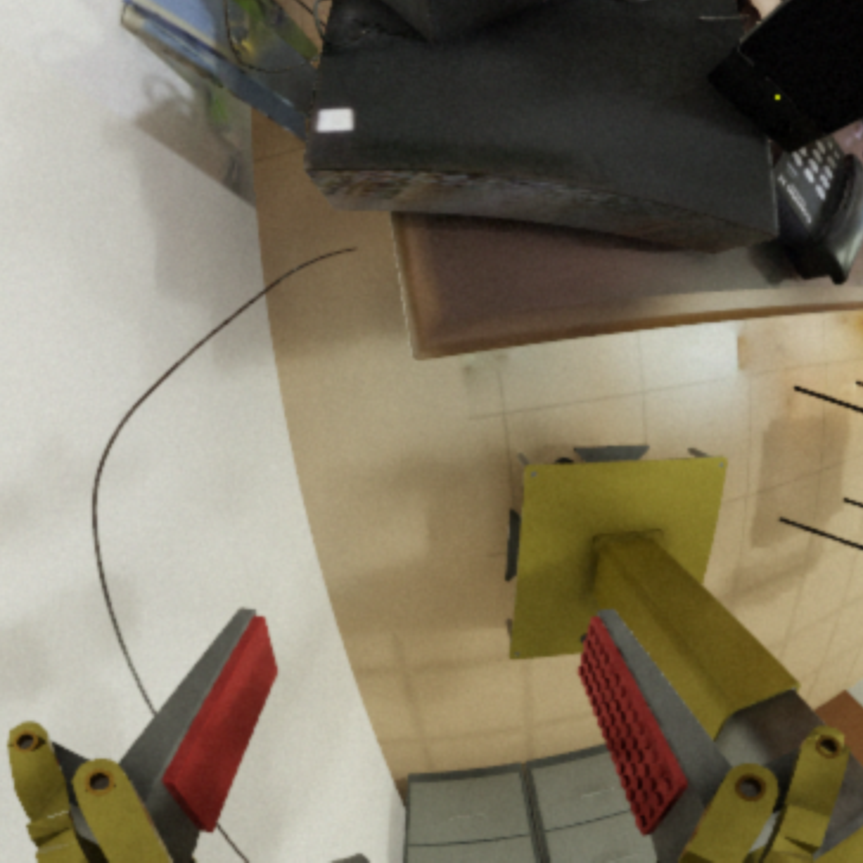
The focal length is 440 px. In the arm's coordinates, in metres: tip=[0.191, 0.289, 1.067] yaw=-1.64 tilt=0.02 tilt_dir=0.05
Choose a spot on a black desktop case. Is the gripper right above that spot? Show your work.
Black desktop case: pixel (380, 136)
Spot straight below the gripper: (432, 372)
Gap right in the picture ≈ -0.030 m
Gap up in the picture ≈ 0.209 m
Picture right, in the arm's axes = (cos(yaw), sin(yaw)) = (cos(-1.64), sin(-1.64)) = (-0.069, -0.998)
Picture up, in the arm's axes = (-sin(yaw), cos(yaw)) = (0.998, -0.069)
Move = gap right · picture right + gap up · picture up = -0.030 · (-0.069, -0.998) + 0.209 · (0.998, -0.069) = (0.211, 0.016) m
Target = tip + move = (0.191, 0.289) + (0.211, 0.016) = (0.402, 0.305) m
Length of the move = √(0.211² + 0.016²) = 0.212 m
Lined up (within 0.02 m)? 0.212 ≥ 0.02, so no
